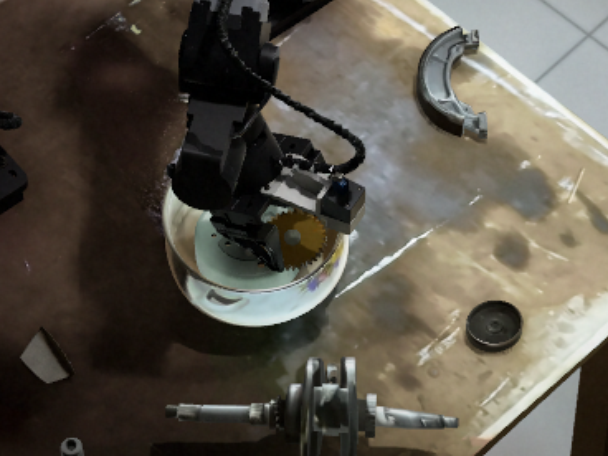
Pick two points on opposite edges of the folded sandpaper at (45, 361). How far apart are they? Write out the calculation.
Actual span ≈ 3.5 cm
Edge pixels: (34, 373), (60, 347)
Apparent span = √((60 − 34)² + (373 − 347)²) = 37 px
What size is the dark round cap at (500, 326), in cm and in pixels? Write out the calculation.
Actual span ≈ 5.3 cm
Edge pixels: (466, 326), (522, 326)
Apparent span = 522 − 466 = 56 px
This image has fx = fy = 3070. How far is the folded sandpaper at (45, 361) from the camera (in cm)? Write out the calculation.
Distance from the camera = focal length × actual span ÷ apparent span = 3070 × 3.5 ÷ 37 = 290.4 cm
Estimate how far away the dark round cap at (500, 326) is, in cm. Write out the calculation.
Distance from the camera = focal length × actual span ÷ apparent span = 3070 × 5.3 ÷ 56 = 290.6 cm
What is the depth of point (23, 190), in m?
3.01
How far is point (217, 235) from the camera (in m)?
2.96
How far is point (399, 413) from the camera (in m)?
2.83
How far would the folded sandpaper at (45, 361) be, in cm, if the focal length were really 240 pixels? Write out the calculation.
Distance from the camera = focal length × actual span ÷ apparent span = 240 × 3.5 ÷ 37 = 22.7 cm
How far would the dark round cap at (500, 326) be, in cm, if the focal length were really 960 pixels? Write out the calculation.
Distance from the camera = focal length × actual span ÷ apparent span = 960 × 5.3 ÷ 56 = 90.9 cm
